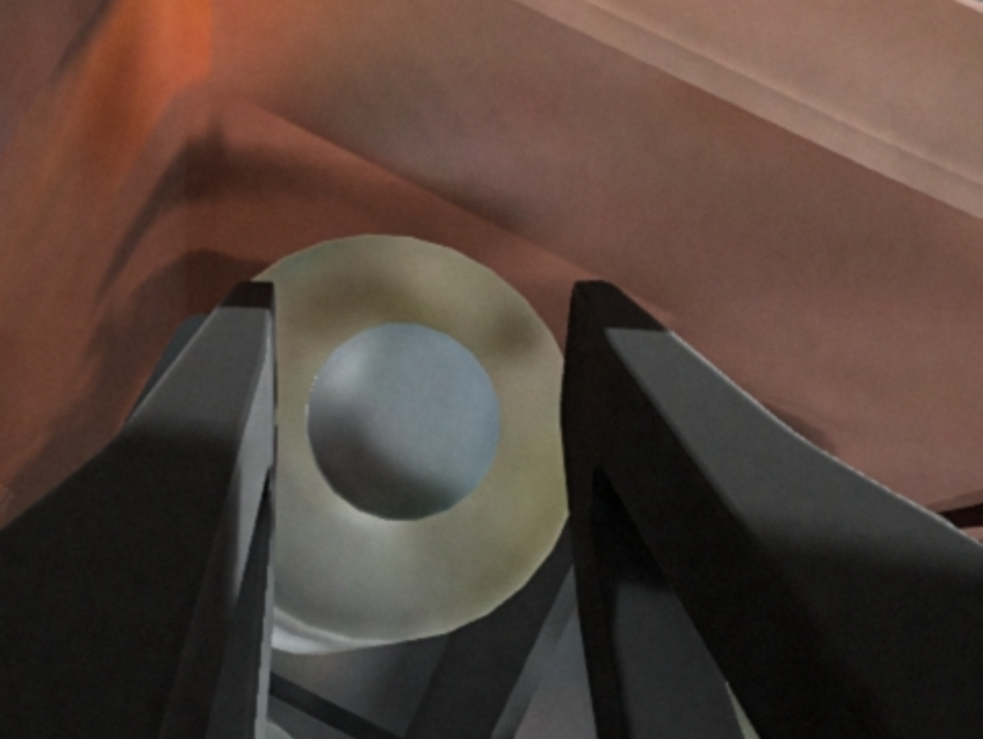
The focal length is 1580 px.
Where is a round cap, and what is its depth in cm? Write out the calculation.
Location: (414, 390)
Endpoints: (403, 323), (403, 520)
Size in pixels = 520 - 323 = 197 px
Real size ≈ 1.6 cm
Distance = focal length · real size / size in pixels = 1580 · 1.6 / 197 = 12.8 cm
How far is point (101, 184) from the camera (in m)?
0.136
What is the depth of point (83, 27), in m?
0.108
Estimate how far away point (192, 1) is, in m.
0.131
